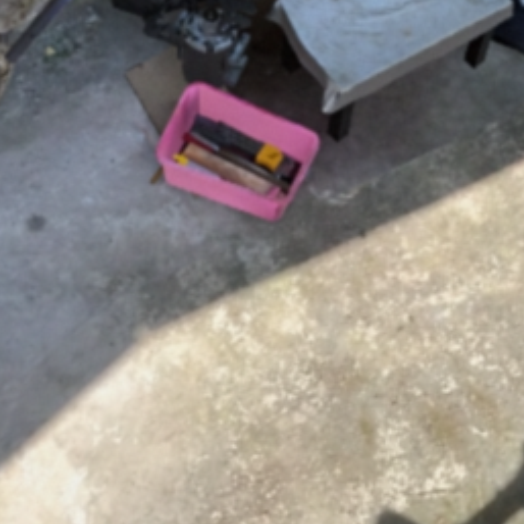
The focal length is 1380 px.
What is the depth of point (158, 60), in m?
3.153
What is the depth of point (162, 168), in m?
2.985
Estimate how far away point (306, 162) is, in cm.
289.0
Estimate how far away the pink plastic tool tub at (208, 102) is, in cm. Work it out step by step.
Actual size ≈ 30.8 cm
Opposite edges: (167, 124), (299, 183)
Size in the image = √((299 - 167)² + (183 - 124)²) = 145 px
Distance = focal length · actual size / size in the image = 1380 · 30.8 / 145 = 293.1 cm
